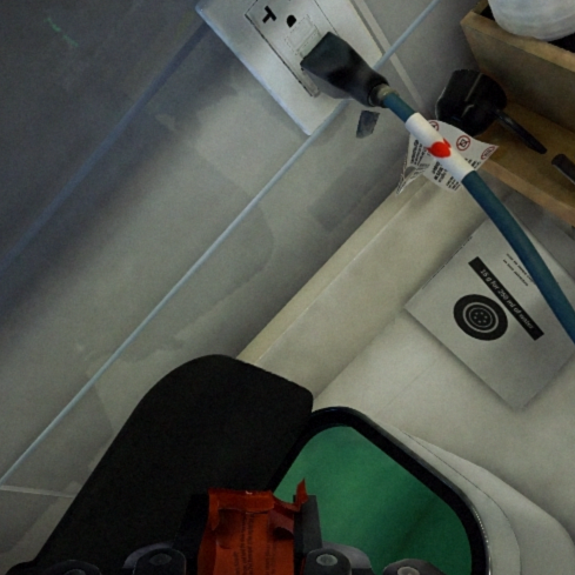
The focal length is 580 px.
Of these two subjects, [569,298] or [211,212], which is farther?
[569,298]

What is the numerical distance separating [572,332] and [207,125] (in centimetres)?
22.0

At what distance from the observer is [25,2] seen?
25.1 centimetres

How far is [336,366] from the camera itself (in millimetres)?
525

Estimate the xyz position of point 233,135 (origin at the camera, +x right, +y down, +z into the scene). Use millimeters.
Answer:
(-32, -90, 345)

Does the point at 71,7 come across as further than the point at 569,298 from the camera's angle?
No

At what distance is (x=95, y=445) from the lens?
0.449m

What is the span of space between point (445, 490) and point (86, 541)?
0.141 metres

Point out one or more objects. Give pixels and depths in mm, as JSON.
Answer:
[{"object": "blue cable", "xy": [455, 155], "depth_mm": 271}, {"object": "black power plug", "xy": [336, 69], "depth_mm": 309}]

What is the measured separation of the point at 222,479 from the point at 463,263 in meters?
0.311

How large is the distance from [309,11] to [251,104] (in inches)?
2.34

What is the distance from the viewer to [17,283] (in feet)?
1.085

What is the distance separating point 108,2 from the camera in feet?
0.878

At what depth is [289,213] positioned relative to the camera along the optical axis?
1.335ft

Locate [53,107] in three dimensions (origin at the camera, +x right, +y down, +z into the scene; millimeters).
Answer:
(-114, -88, 283)

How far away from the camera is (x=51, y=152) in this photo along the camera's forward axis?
0.970 feet

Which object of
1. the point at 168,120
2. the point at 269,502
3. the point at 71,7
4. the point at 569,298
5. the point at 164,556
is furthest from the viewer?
the point at 569,298

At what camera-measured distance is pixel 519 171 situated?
14.15 inches
